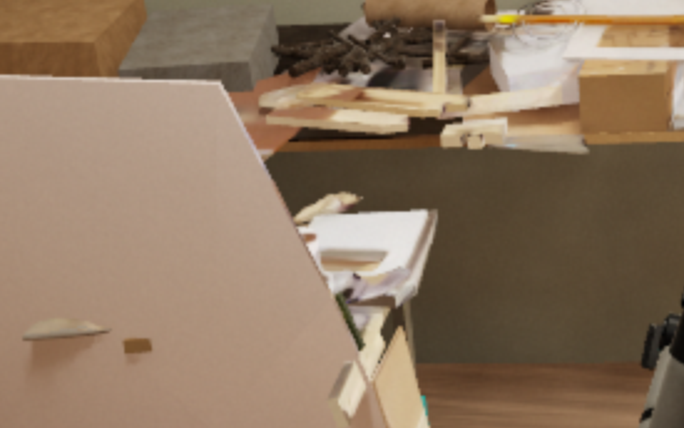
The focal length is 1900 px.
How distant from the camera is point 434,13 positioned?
3.496 meters

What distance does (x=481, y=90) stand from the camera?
3.354m

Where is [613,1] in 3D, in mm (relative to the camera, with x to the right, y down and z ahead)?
(484, -380, 3377)

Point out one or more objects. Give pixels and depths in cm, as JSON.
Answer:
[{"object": "cardboard tube", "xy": [424, 8], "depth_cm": 350.4}]

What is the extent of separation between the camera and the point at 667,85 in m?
3.081

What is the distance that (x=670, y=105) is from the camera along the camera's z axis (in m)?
3.107

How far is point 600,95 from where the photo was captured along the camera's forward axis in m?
3.095

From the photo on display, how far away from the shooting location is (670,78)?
3.091 m

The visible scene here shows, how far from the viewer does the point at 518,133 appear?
10.397ft

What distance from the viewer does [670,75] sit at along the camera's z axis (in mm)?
3089
